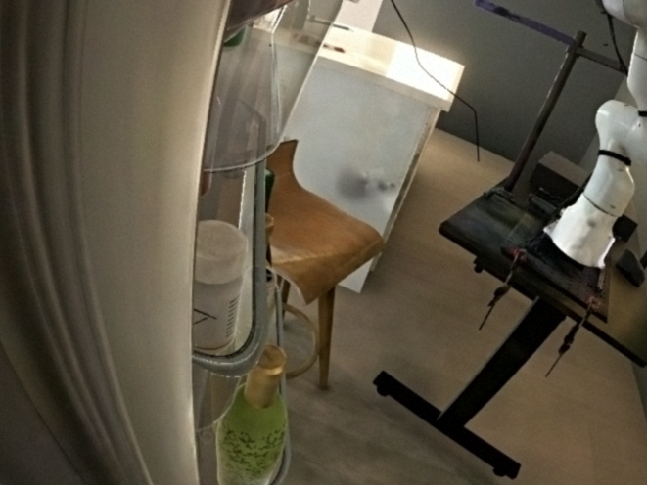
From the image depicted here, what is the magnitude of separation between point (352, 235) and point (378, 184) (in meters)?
0.52

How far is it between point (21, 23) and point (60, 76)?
2.5 centimetres

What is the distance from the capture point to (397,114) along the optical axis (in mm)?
1335

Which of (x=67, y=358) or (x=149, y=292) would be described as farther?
(x=149, y=292)

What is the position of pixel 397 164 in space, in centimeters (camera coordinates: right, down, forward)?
(26.4, -28.2, 142.4)

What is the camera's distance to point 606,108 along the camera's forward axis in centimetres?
74.0

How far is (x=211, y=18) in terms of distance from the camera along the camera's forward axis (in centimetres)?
9.0

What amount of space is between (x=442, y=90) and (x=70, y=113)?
1474 millimetres

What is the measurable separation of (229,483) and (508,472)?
3.582 ft

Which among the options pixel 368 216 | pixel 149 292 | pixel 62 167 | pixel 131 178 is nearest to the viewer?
pixel 62 167

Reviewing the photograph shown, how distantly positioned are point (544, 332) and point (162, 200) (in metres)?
0.97

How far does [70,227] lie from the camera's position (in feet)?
0.34

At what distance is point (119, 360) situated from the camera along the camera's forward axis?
163 millimetres

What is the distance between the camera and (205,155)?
0.12 metres

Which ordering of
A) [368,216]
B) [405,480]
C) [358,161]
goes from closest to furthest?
[405,480], [358,161], [368,216]

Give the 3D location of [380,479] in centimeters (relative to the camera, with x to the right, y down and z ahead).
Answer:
(16.0, 72.1, 107.5)

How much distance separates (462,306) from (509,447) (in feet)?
2.52

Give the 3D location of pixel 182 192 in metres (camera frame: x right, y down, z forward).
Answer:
(-0.043, -0.016, 0.119)

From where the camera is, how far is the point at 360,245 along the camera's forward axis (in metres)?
1.00

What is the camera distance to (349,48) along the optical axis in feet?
5.45

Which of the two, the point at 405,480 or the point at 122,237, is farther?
the point at 405,480

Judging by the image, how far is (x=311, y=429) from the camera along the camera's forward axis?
1178 mm
